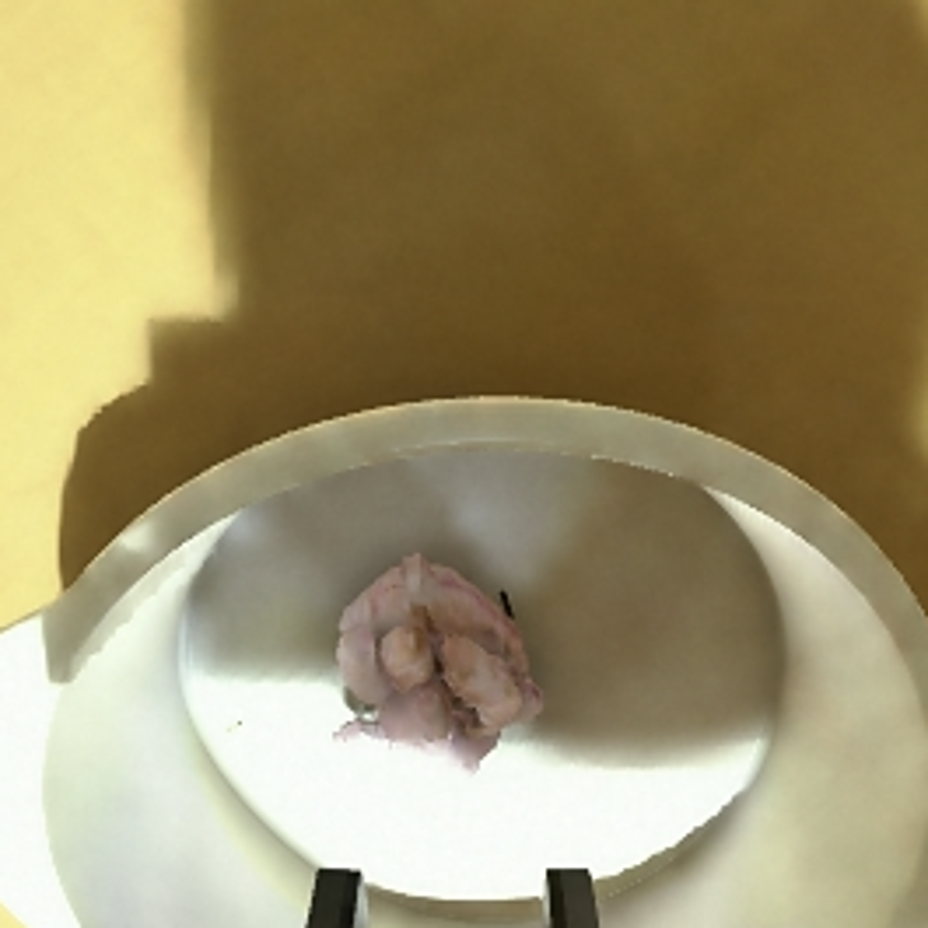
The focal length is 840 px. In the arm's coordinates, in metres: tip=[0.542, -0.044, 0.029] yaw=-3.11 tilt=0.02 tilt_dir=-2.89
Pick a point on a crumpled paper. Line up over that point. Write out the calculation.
Crumpled paper: pixel (449, 649)
Where the gripper would land: (457, 692)
Error right in the image ≈ -0.002 m
Error up in the image ≈ 0.013 m
Image right, in the arm's axes = (cos(yaw), sin(yaw)) = (cos(-3.11), sin(-3.11)) = (-1.000, -0.032)
Image up, in the arm's axes = (-sin(yaw), cos(yaw)) = (0.032, -1.000)
Move = error right * image right + error up * image up = -0.002 * (-1.000, -0.032) + 0.013 * (0.032, -1.000) = (0.002, -0.013) m
Goal = tip + move = (0.542, -0.044) + (0.002, -0.013) = (0.544, -0.057) m
Length of the move = sqrt(0.002^2 + (-0.013)^2) = 0.013 m
Lined up before moving (within 0.02 m)? 0.013 < 0.02, so yes
